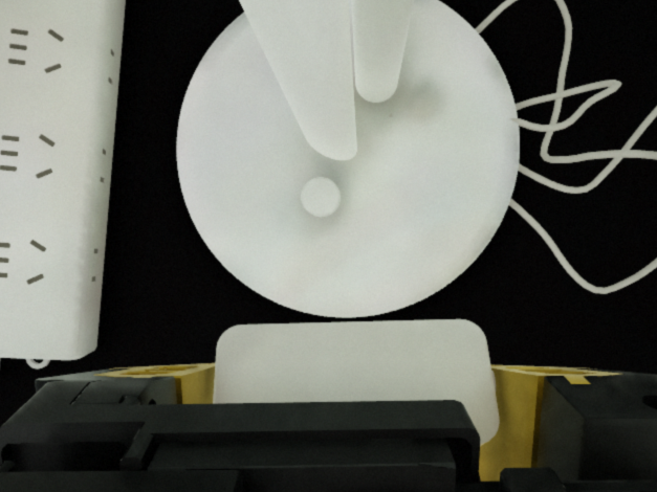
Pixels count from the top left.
**Question:** Measure the white desk lamp at (348,175) to the surface at (576,74), straight line.
A. 0.247 meters
B. 0.115 meters
**Answer:** B

**Question:** Checking: how far is the white desk lamp at (348,175) from my camera right now?
A. 0.249 meters
B. 0.495 meters
C. 0.126 meters
D. 0.982 meters
**Answer:** A

**Question:** hey which is further back, the surface at (70,286) or the surface at (413,456)
A. the surface at (70,286)
B. the surface at (413,456)
**Answer:** A

**Question:** Can you tell how far the surface at (532,351) is from the camera?
A. 0.258 meters
B. 0.564 meters
**Answer:** A

**Question:** what depth is the surface at (201,276) at
A. 0.128 meters
B. 0.269 meters
**Answer:** B

**Question:** Give the depth of the surface at (170,352) relative to the camera.
A. 0.086 meters
B. 0.152 meters
C. 0.270 meters
**Answer:** C

